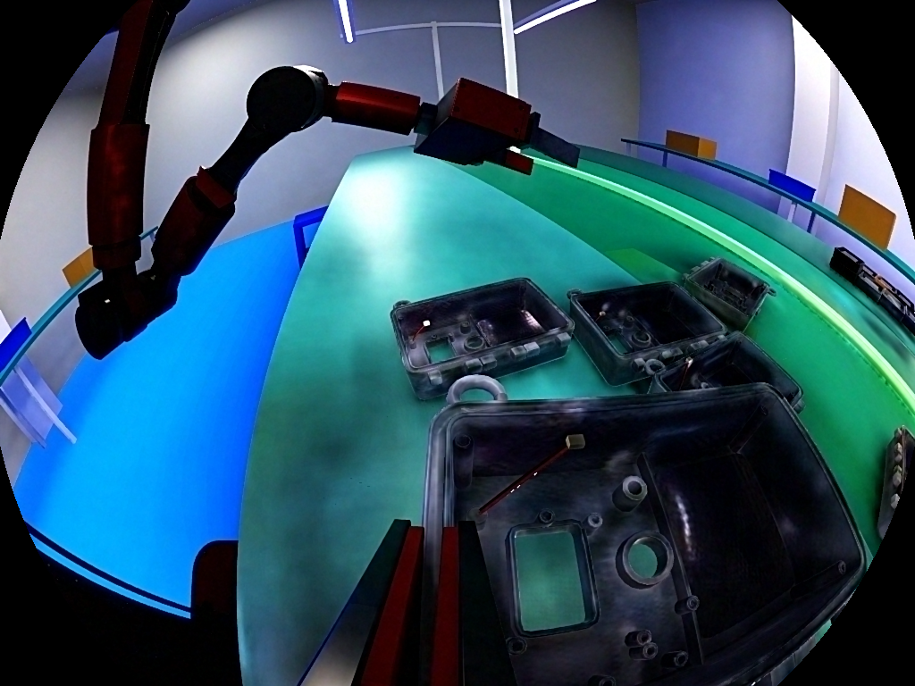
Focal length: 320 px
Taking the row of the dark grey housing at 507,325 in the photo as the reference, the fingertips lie below it.
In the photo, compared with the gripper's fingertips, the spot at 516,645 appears lower.
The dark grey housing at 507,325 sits 0.258 meters from the gripper's fingertips.
